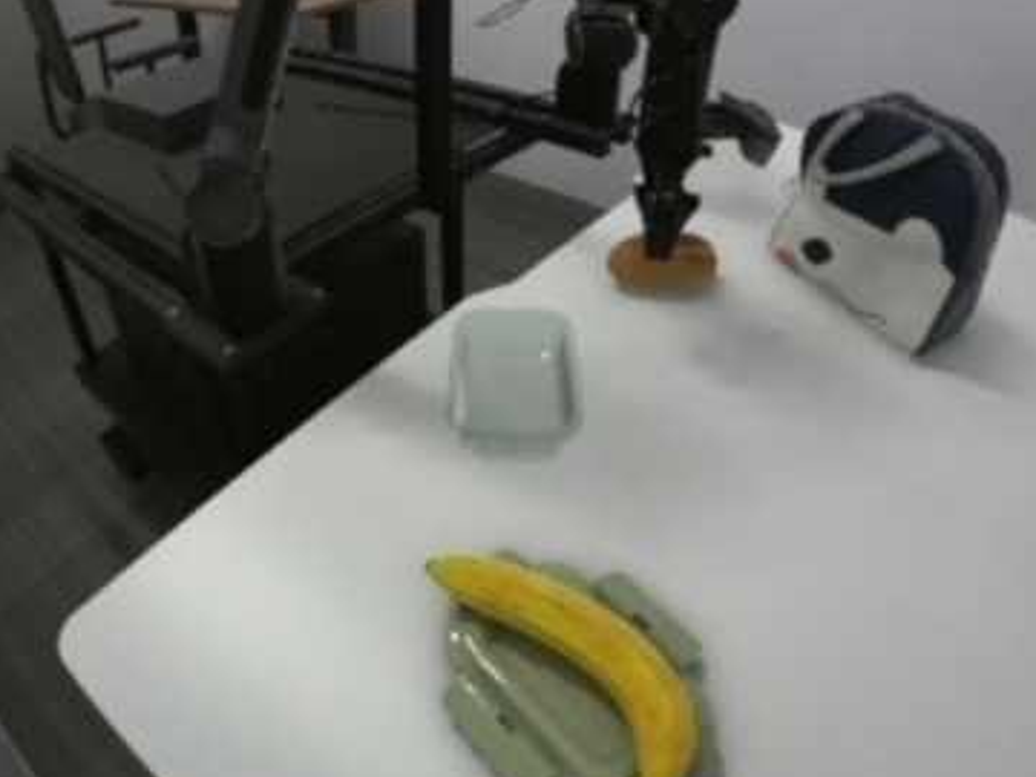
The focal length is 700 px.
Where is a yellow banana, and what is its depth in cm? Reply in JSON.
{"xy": [490, 588], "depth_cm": 37.7}
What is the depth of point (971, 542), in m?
0.460
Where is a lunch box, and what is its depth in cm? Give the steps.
Pixel: (542, 395)
Endpoints: (448, 385), (580, 385)
Size in the image = 580 - 448 = 132 px
Physical size ~ 9.8 cm
Distance = focal length * physical size / size in the image = 700 * 9.8 / 132 = 52.0 cm
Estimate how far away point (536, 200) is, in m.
2.393
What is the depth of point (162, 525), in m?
1.308
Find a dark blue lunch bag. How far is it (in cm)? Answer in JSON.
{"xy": [919, 271], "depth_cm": 59.7}
